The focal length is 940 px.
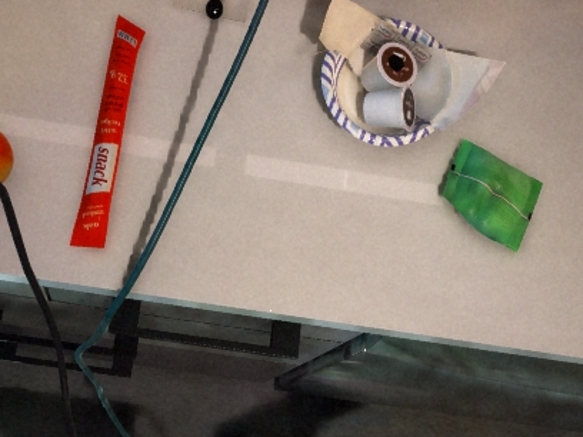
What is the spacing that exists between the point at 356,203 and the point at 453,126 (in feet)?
0.48

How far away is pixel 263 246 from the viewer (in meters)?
0.99

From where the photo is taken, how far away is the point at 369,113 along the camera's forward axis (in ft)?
3.32

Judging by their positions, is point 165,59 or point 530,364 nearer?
point 165,59

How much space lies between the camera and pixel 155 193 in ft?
3.21

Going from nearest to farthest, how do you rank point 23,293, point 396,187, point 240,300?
point 240,300
point 396,187
point 23,293

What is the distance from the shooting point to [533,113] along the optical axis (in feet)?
3.56

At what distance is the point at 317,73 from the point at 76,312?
17.59 inches

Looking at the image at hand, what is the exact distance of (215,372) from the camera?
1.71 metres

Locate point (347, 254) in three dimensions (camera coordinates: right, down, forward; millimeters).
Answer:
(59, 39, 1002)

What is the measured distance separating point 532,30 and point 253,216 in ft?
1.32

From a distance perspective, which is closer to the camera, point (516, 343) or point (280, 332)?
point (516, 343)

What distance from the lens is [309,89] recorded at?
1.04m

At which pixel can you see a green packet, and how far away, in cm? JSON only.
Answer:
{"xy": [510, 190], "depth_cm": 102.9}

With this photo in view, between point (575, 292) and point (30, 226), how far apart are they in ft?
1.92

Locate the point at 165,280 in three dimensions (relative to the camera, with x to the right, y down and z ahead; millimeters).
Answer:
(-129, 64, 958)

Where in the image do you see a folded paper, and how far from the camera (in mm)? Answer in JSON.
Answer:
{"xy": [463, 86], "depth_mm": 1023}

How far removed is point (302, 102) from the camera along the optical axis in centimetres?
103.6

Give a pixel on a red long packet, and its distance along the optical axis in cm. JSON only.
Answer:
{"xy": [85, 226], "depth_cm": 95.0}

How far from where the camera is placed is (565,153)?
108.1 cm
